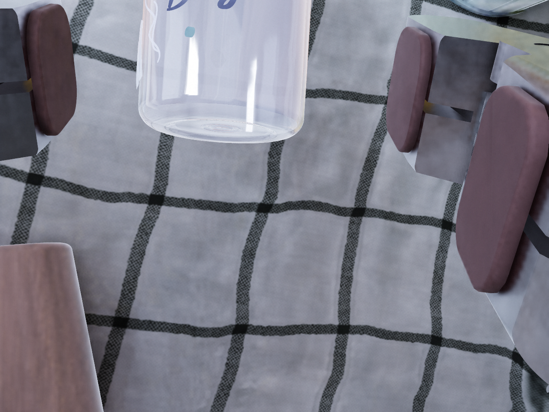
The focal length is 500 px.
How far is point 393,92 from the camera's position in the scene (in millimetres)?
145

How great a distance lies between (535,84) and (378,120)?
20.0cm

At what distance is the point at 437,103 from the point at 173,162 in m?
0.15

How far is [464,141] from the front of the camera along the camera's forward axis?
117 millimetres

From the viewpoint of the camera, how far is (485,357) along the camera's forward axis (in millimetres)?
275

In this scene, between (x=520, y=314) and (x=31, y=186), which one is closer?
(x=520, y=314)

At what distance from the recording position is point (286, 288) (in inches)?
10.01

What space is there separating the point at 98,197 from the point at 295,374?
13.0 centimetres

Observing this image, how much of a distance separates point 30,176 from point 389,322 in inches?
7.51

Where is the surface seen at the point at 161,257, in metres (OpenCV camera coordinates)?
(-0.054, 0.024, 0.241)

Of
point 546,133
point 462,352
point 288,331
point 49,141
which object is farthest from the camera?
point 462,352

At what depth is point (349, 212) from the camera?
10.36 inches

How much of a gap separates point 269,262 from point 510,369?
0.482 feet

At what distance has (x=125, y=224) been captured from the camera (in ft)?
0.78

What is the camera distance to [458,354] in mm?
274

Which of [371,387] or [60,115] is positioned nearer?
[60,115]

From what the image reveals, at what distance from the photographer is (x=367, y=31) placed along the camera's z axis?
26.9cm

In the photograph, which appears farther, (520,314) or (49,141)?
(49,141)

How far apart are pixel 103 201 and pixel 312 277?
109mm

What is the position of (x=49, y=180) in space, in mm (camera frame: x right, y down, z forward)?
(-103, -12, 230)

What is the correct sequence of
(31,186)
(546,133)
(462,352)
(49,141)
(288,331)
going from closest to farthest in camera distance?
(546,133), (49,141), (31,186), (288,331), (462,352)

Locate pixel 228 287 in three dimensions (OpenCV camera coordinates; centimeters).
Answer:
(-2.2, 4.0, 24.8)

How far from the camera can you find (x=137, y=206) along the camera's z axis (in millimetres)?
239
